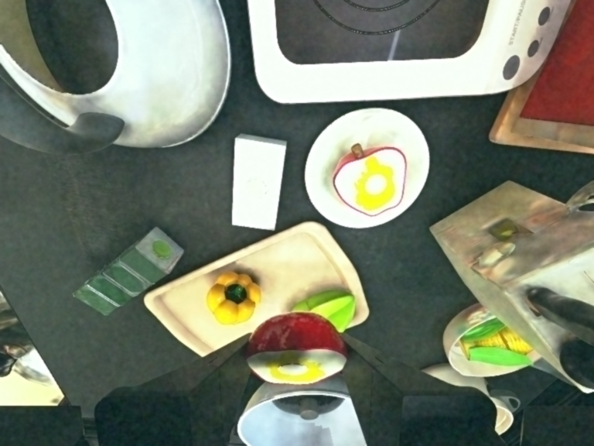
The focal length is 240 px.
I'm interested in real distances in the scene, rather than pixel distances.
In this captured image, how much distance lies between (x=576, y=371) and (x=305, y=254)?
18.3 cm

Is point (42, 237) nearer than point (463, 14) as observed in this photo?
No

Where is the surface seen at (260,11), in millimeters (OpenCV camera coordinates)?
(-20, -114, 128)

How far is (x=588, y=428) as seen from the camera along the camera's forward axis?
0.061 meters

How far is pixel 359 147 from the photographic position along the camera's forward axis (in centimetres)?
16.6

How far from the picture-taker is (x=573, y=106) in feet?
0.460

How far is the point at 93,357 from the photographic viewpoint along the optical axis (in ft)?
1.069

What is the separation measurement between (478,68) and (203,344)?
374mm

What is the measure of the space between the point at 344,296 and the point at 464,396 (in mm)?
179

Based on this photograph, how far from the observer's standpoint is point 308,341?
0.114 metres

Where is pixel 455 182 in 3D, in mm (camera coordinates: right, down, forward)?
(139, -36, 210)

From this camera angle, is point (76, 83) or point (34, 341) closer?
point (76, 83)

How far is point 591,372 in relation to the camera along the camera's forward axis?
0.110 m

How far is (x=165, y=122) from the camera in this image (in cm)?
13.8

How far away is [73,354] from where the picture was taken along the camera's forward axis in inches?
12.69

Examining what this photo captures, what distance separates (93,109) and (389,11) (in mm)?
163

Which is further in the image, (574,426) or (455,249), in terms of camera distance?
(455,249)
